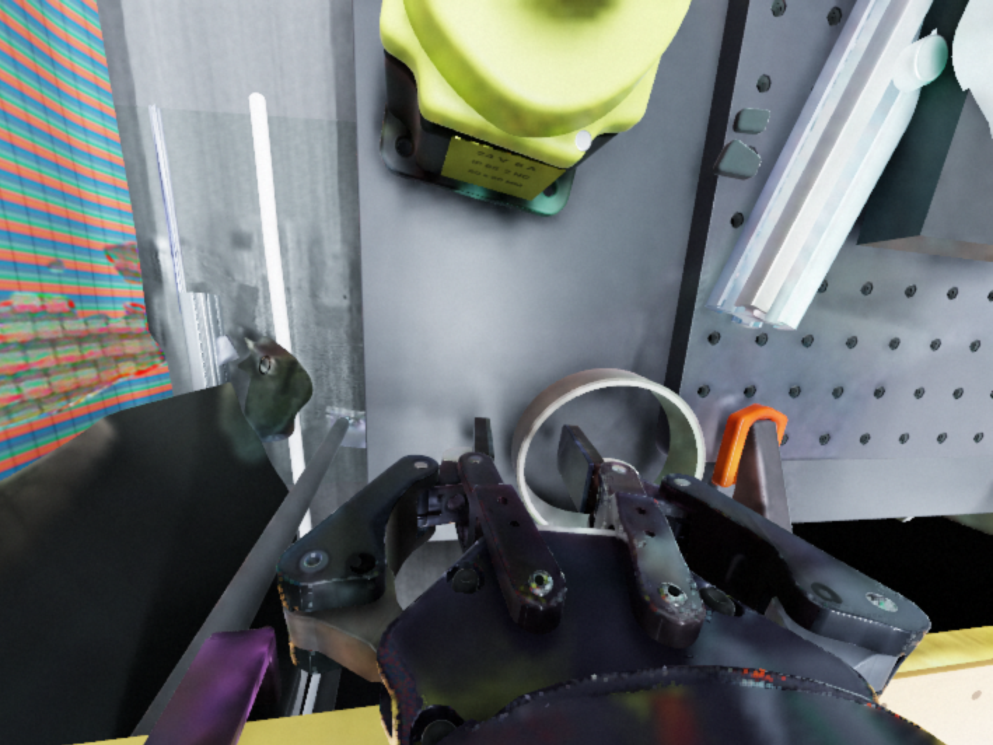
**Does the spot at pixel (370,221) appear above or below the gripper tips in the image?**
Above

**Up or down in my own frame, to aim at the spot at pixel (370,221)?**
Up

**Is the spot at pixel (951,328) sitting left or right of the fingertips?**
Right

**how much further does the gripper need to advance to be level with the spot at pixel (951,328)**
4.2 centimeters

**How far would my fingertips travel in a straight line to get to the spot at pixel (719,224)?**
12.7 centimeters

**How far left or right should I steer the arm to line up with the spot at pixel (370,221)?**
6.7 centimeters to the left

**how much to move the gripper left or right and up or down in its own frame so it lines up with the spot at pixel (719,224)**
8.3 centimeters to the right; 9.3 centimeters up

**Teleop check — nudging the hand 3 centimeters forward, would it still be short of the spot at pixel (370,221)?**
No

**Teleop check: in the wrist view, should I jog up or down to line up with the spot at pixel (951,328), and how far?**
4.6 centimeters up

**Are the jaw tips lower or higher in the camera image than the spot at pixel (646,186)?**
Lower

